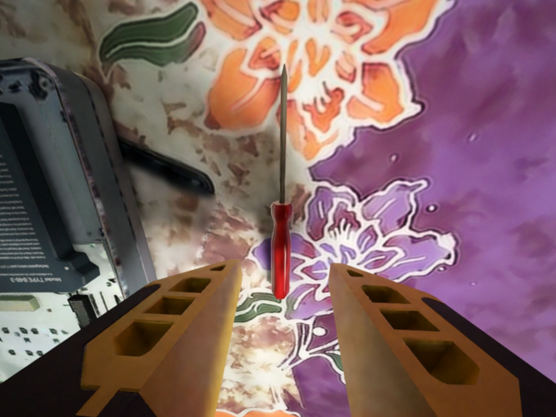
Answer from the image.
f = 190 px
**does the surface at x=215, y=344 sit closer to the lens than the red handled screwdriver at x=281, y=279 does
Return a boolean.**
true

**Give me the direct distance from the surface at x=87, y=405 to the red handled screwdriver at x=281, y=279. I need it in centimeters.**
~8.4cm

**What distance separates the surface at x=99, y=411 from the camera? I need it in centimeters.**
~3.0cm

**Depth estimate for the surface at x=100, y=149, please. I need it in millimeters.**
~86mm

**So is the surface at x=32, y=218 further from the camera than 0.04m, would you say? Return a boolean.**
true

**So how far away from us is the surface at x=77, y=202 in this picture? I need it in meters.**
~0.088m

